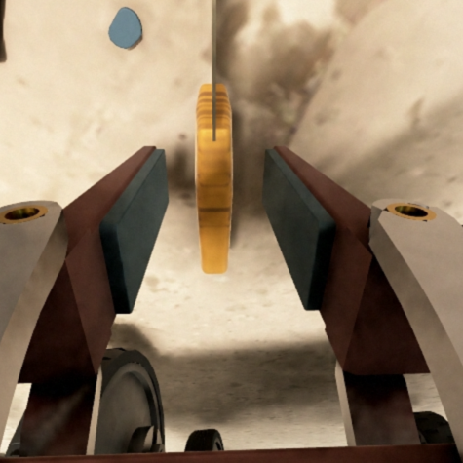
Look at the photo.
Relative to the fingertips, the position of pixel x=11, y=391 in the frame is lower.
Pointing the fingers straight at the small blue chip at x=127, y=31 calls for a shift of 31 millimetres to the left and 46 millimetres up.
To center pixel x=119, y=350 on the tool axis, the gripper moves 79 millimetres to the left and 168 millimetres down.
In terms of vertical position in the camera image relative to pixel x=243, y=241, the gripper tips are further up.
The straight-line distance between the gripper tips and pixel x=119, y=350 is 201 millimetres.
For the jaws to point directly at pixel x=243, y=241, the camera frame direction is down.
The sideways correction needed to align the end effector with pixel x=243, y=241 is 18 millimetres to the right.
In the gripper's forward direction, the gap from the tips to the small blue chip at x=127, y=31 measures 27 millimetres.
